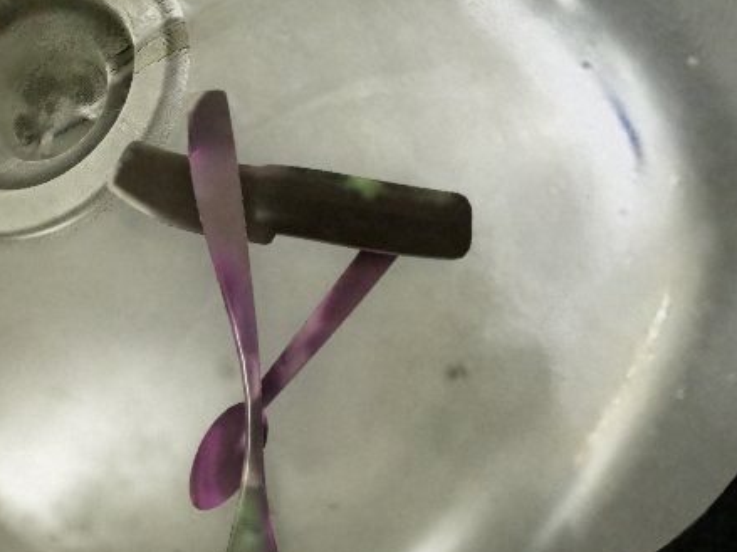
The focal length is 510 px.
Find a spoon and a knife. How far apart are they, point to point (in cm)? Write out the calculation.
Spoon: at (306, 348), depth ~ 15.2 cm
Knife: at (323, 218), depth ~ 14.9 cm
Gap across the image ~ 3.9 cm
Depth gap = 15.2 - 14.9 = 0.3 cm
Distance = sqrt(gap across the image**2 + depth gap**2) = sqrt(3.9**2 + 0.3**2) = 3.9 cm
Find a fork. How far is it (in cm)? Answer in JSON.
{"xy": [256, 525], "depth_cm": 14.0}
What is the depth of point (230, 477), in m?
0.146
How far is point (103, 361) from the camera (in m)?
0.152
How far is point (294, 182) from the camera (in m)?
0.149
